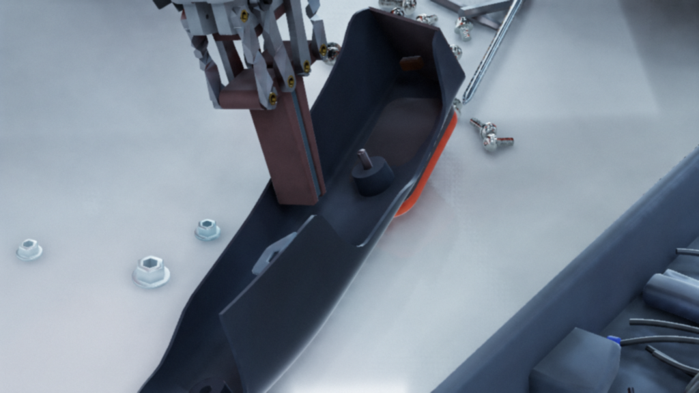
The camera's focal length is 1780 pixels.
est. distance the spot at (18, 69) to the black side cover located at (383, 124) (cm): 23.6
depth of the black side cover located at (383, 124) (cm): 95.1
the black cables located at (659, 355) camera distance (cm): 81.2
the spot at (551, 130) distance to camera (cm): 99.0
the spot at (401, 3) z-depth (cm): 109.3
